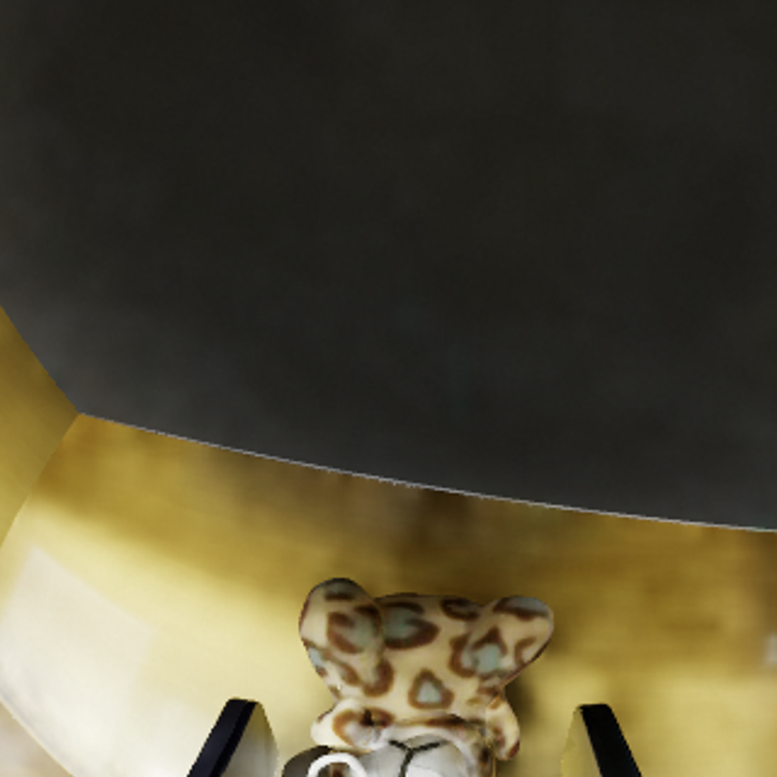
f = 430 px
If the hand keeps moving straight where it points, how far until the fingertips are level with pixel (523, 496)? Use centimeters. Still 5.7cm.
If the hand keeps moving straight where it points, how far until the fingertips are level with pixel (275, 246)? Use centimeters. Still 1.7cm.
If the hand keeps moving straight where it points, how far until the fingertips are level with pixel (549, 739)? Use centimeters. Still 0.8cm.
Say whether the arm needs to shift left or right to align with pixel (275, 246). Should be left.
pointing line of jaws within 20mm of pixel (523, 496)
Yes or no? no
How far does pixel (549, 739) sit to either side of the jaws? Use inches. Around 1.2in right.
